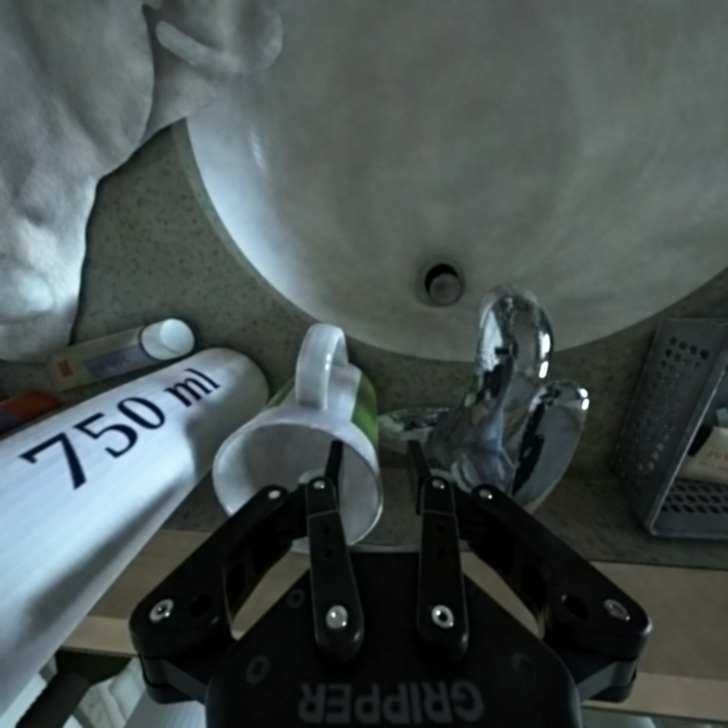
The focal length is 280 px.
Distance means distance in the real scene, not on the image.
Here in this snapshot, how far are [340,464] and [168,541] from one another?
0.163 metres

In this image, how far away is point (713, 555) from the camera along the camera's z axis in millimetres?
195

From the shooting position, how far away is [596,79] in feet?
0.836

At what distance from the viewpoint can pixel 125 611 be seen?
0.540 feet

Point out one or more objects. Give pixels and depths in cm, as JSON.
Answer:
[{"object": "grey basket", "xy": [660, 383], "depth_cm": 20.3}]

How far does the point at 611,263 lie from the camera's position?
28.7 centimetres

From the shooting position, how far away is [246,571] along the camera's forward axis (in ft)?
0.331

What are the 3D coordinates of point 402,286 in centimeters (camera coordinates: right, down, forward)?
(4.9, -9.8, 36.0)

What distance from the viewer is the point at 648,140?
0.259 metres

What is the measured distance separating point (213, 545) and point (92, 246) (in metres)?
0.253

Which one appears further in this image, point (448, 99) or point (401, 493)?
point (448, 99)

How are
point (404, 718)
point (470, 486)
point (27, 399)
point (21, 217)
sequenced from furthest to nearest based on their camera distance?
point (27, 399), point (21, 217), point (470, 486), point (404, 718)

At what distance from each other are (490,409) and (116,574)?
187 millimetres

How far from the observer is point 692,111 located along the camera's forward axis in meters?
0.237

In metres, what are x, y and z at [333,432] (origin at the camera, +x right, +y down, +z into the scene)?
(-0.014, 0.032, 0.135)

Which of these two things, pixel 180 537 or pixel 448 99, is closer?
pixel 180 537

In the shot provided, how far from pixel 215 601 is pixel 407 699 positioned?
2.10 inches

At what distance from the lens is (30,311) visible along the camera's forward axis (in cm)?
22.0
